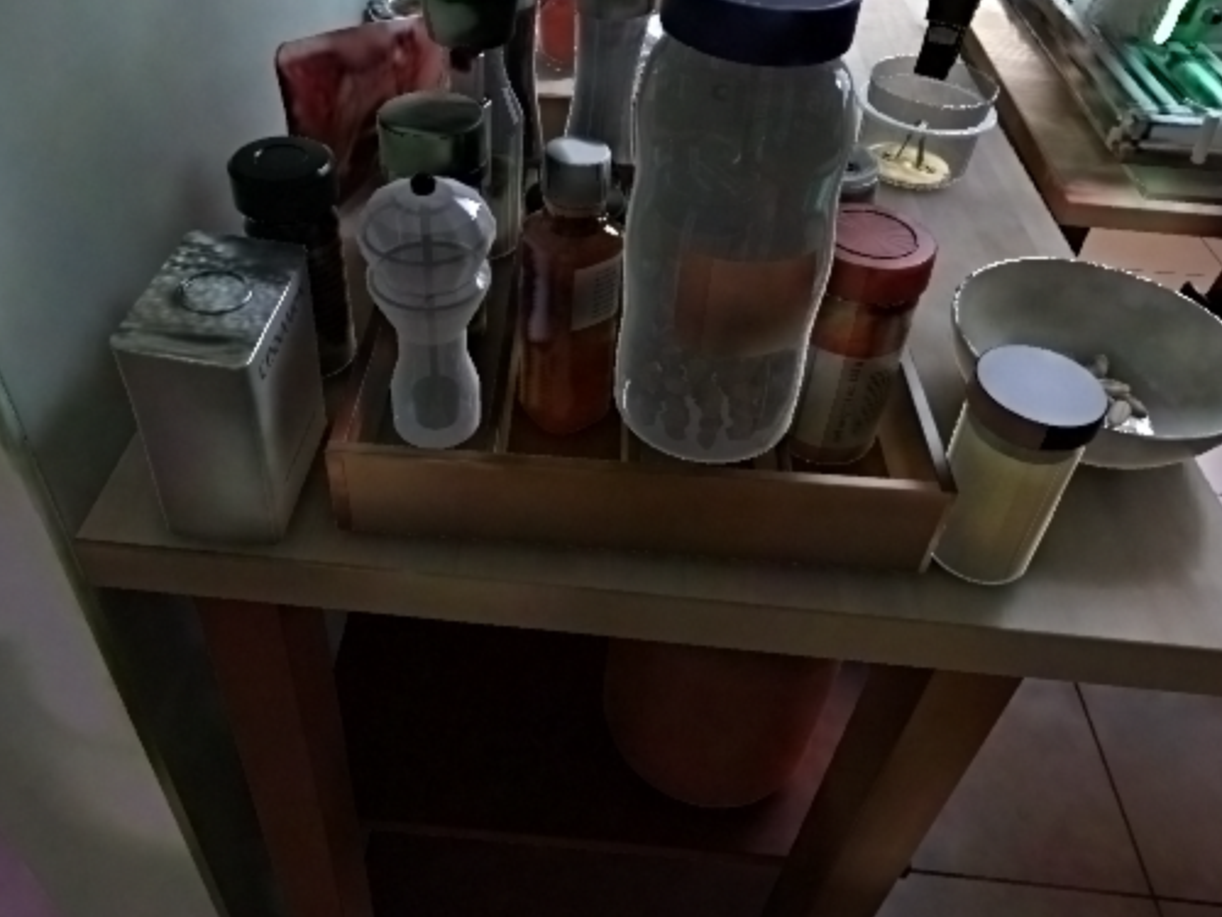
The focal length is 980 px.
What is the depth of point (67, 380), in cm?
41.7
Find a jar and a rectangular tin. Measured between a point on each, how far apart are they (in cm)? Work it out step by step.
Jar: pixel (741, 116), depth ≈ 31.5 cm
Rectangular tin: pixel (196, 375), depth ≈ 36.9 cm
Offset in the image plane ≈ 21.2 cm
Depth offset = 36.9 - 31.5 = 5.4 cm
Straight-line distance = sqrt(offset in the image plane^2 + depth offset^2) = sqrt(21.2^2 + 5.4^2) = 21.9 cm
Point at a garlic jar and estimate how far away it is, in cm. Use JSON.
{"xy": [1042, 431], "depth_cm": 37.2}
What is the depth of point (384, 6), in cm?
88.6
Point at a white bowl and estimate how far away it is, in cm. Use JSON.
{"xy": [1079, 314], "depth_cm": 54.6}
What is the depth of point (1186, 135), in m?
0.812
